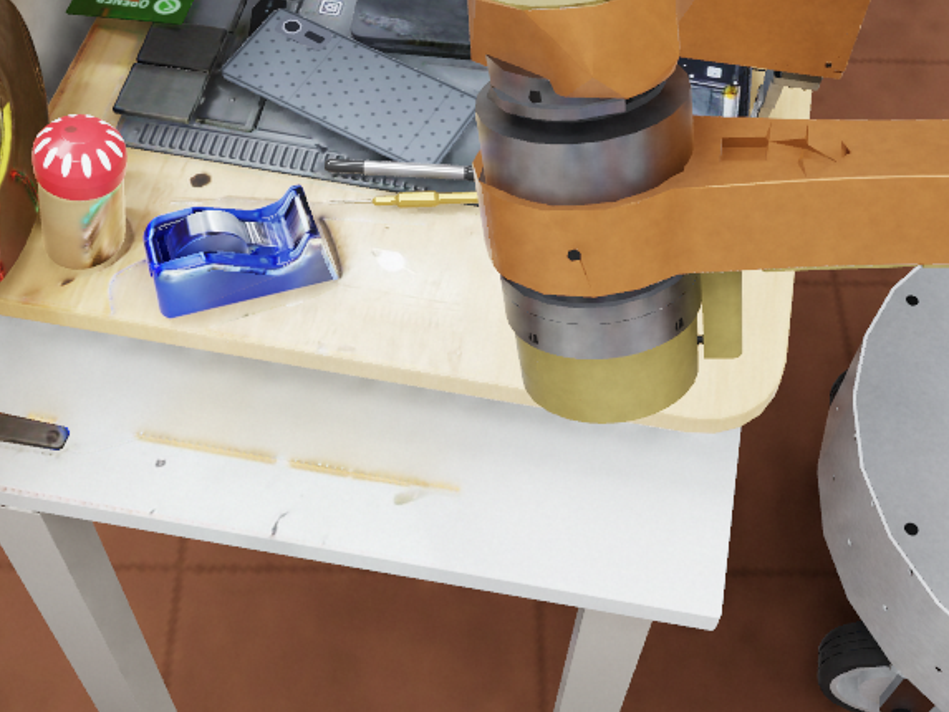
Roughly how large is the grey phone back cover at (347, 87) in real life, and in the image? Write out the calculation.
Physical size ≈ 15.7 cm
Edge pixels: (247, 41), (458, 139)
Size in pixels = √((458 − 247)² + (139 − 41)²) = 233 px
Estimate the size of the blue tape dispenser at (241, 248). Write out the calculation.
Physical size ≈ 9.7 cm
Edge pixels: (149, 270), (321, 230)
Size in pixels = √((321 − 149)² + (270 − 230)²) = 177 px
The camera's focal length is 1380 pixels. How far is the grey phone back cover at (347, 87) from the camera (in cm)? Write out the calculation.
Depth = focal length × physical size ÷ size in pixels = 1380 × 15.7 ÷ 233 = 93.0 cm
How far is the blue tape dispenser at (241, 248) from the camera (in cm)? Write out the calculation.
Depth = focal length × physical size ÷ size in pixels = 1380 × 9.7 ÷ 177 = 75.6 cm
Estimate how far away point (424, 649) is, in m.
1.49
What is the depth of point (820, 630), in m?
1.51
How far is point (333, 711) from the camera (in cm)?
144.9
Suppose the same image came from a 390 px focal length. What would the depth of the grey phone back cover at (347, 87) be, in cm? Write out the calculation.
Depth = focal length × physical size ÷ size in pixels = 390 × 15.7 ÷ 233 = 26.3 cm
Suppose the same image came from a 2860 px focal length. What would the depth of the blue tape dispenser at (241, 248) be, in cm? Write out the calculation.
Depth = focal length × physical size ÷ size in pixels = 2860 × 9.7 ÷ 177 = 156.7 cm
